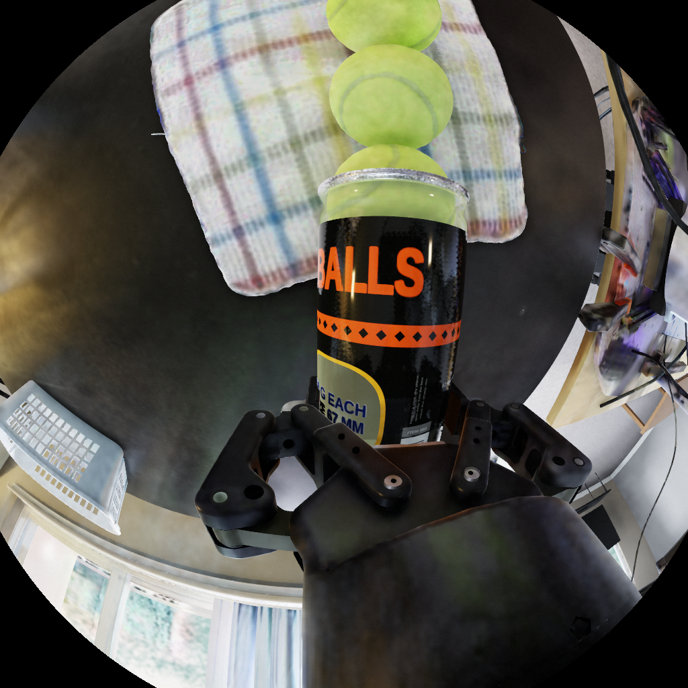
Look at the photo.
the spot at (199,341) camera distance: 21.5cm
estimated depth of the white plastic basket seen at (106,455): 26.7cm
distant one of the spot at (177,373), the tennis ball seen at (412,115): the spot at (177,373)
the tennis ball seen at (412,115) / the spot at (398,281) distance: 8.0cm
more distant of the spot at (469,225) / the spot at (398,281): the spot at (469,225)
